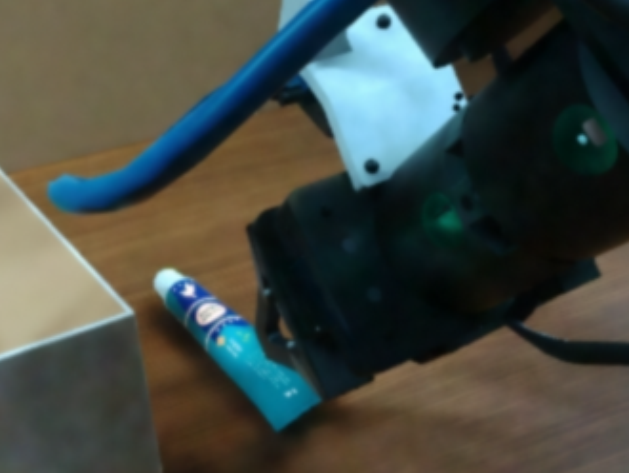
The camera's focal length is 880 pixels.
Looking through the camera, pixel (x=443, y=462) is about fifteen inches away.
The distance between the lens and pixel (x=260, y=233) is twelve inches.
From pixel (x=443, y=348) to pixel (x=48, y=344) it is five inches.
Out of pixel (x=443, y=348) and pixel (x=466, y=205), closest to the camera is pixel (x=466, y=205).
The depth of pixel (x=90, y=372) is eleven inches.
The camera's distance to pixel (x=166, y=355) comes out to eighteen inches.
Pixel (x=48, y=344) appears at a camera distance of eleven inches.
